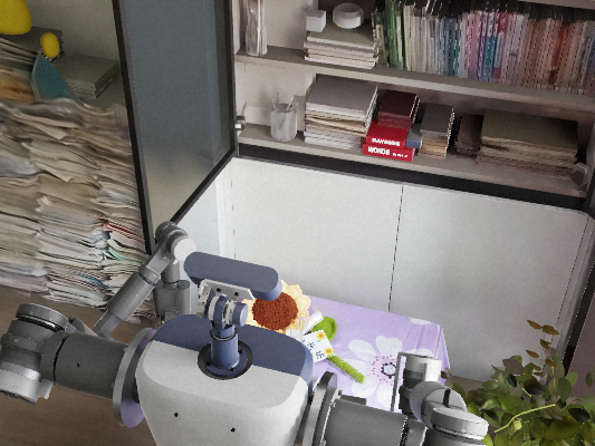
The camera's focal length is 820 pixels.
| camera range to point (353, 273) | 2.65 m |
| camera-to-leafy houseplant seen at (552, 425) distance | 2.18 m |
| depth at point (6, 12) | 2.54 m |
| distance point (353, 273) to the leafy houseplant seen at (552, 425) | 0.78 m |
